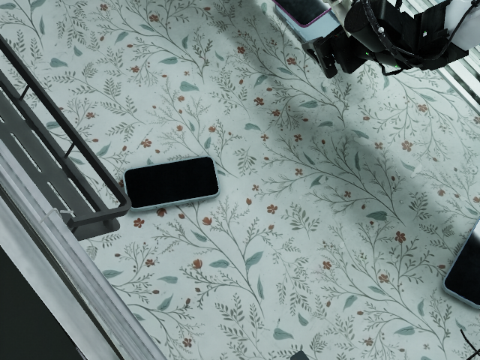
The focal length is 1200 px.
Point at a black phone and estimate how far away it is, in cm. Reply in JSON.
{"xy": [169, 179], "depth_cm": 192.9}
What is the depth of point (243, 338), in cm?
182.5
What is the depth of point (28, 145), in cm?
156.5
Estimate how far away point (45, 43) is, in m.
2.05
